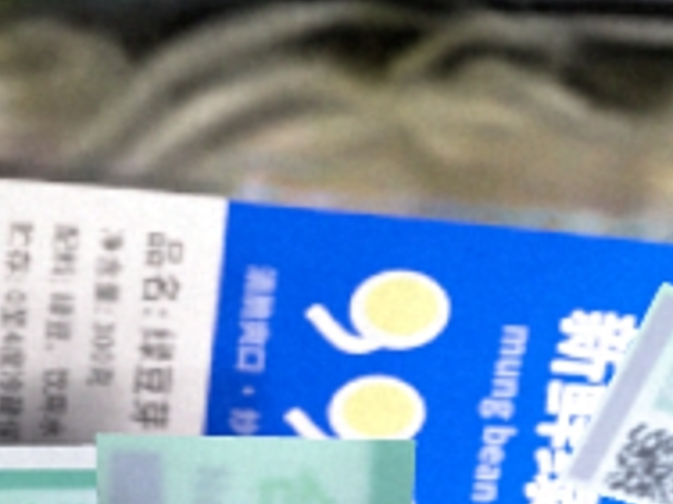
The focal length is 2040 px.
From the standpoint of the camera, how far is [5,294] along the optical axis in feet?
0.70

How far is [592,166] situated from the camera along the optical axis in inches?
8.29

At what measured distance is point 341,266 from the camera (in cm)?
21.5

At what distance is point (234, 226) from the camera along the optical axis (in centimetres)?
21.3

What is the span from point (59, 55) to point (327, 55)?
0.090 feet

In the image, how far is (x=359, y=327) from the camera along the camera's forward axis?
0.22 meters

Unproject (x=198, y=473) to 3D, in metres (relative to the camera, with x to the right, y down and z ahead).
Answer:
(-0.007, 0.012, 0.110)

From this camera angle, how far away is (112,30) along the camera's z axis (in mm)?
209

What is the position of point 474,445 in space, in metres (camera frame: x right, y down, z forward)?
(0.015, 0.021, 0.225)

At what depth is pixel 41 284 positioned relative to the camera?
0.701ft

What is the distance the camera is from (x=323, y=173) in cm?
21.1

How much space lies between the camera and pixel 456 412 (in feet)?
0.73

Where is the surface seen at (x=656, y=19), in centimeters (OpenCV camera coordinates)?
(3.2, -2.3, 20.7)

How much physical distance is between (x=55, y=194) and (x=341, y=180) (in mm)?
30
